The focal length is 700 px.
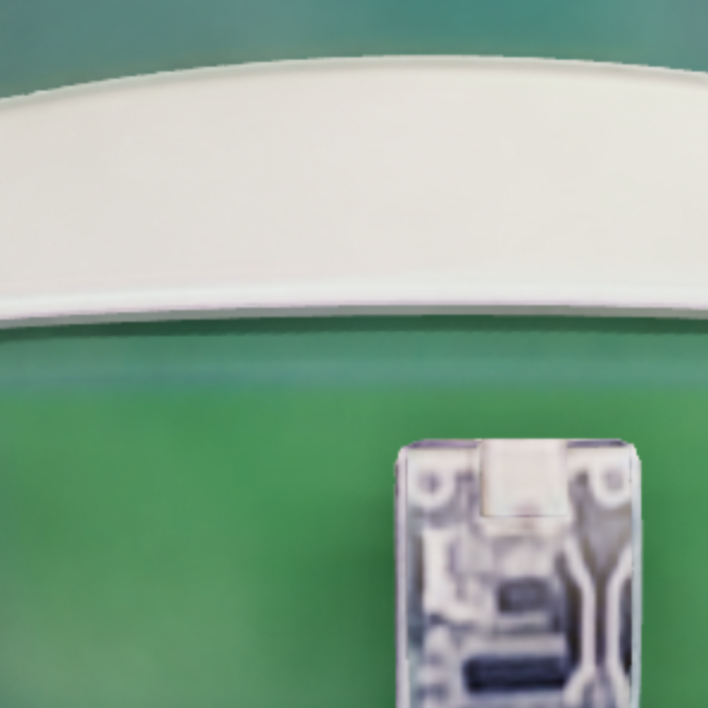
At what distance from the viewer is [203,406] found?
11.6 centimetres

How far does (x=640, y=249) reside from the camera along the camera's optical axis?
0.101 m

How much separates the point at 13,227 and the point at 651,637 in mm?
131

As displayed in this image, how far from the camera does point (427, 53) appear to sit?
110 millimetres

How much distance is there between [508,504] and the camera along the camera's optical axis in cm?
6.4

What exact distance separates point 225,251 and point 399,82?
0.039 meters

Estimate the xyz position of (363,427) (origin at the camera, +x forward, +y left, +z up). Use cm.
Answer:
(11.2, -0.2, -1.2)

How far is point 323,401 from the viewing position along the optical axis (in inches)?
4.47

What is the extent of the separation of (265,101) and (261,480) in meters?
0.062

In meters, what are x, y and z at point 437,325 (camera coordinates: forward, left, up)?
(0.113, -0.014, 0.005)

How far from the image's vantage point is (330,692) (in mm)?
108

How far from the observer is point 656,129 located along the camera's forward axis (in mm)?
103

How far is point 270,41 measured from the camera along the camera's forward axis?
0.372 feet

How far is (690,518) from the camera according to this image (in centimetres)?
10.5

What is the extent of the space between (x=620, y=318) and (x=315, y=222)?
0.171 ft

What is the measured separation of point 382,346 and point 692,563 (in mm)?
64

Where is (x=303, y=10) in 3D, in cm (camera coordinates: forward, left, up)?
(11.4, 1.0, 6.0)
